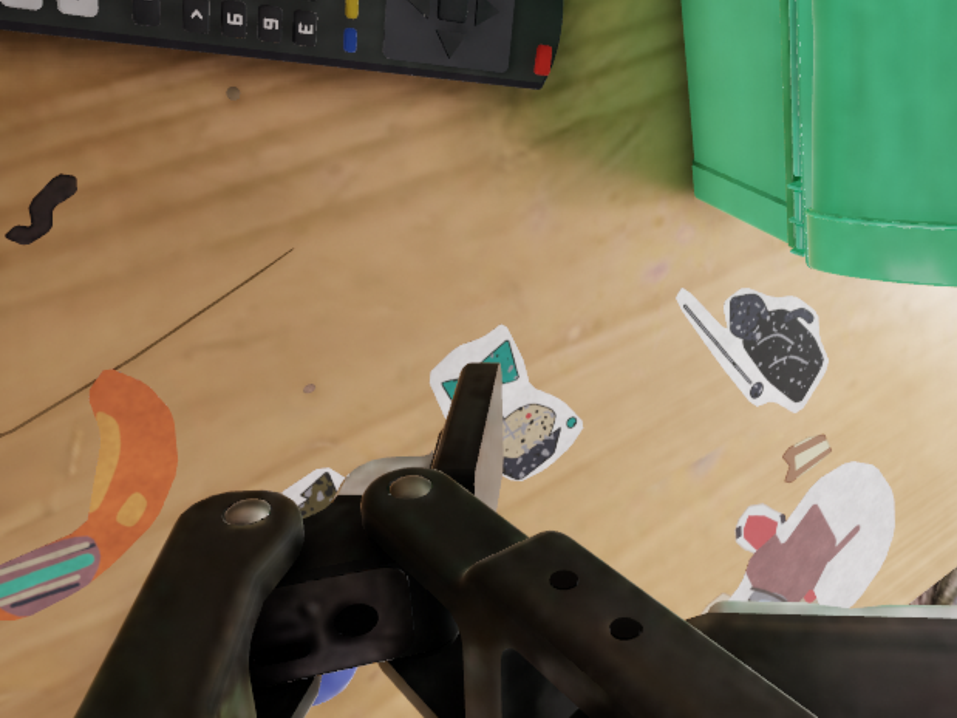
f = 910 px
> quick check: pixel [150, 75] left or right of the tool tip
left
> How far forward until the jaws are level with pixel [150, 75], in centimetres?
6.9
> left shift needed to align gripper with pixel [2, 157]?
Yes.
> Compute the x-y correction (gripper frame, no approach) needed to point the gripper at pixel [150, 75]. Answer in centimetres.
left: 13.5, then up: 4.3
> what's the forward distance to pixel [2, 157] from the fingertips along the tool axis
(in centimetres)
4.9
